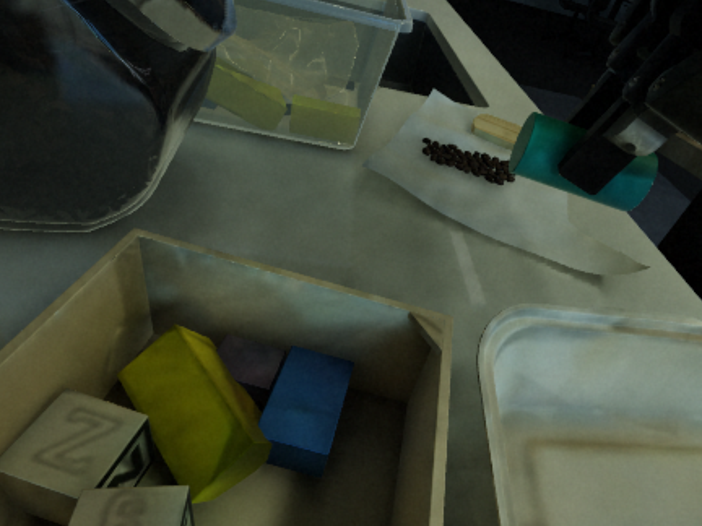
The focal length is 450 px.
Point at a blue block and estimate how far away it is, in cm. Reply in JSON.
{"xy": [304, 448], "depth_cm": 16.6}
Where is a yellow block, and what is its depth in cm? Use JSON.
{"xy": [216, 448], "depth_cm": 15.6}
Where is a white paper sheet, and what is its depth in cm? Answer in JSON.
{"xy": [403, 159], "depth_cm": 41.1}
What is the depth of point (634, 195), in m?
0.204
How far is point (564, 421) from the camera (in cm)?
20.0
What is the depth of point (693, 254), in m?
0.677
